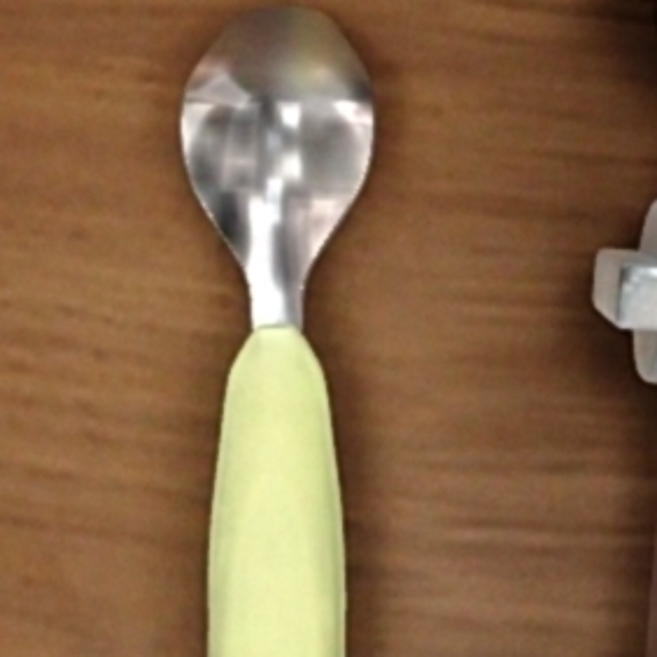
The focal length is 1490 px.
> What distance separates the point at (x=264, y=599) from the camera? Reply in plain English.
From where the picture was taken, the point at (x=264, y=599) is about 22.9 cm away.
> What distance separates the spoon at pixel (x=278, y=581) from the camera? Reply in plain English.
From where the picture was taken, the spoon at pixel (x=278, y=581) is about 22.9 cm away.
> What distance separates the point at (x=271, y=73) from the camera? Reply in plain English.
From where the picture was taken, the point at (x=271, y=73) is about 22.4 cm away.
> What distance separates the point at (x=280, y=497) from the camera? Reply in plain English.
From where the picture was taken, the point at (x=280, y=497) is about 22.8 cm away.
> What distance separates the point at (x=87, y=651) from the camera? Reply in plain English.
From where the picture was taken, the point at (x=87, y=651) is about 24.7 cm away.
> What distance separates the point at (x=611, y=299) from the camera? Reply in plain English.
From where the picture was taken, the point at (x=611, y=299) is about 20.9 cm away.
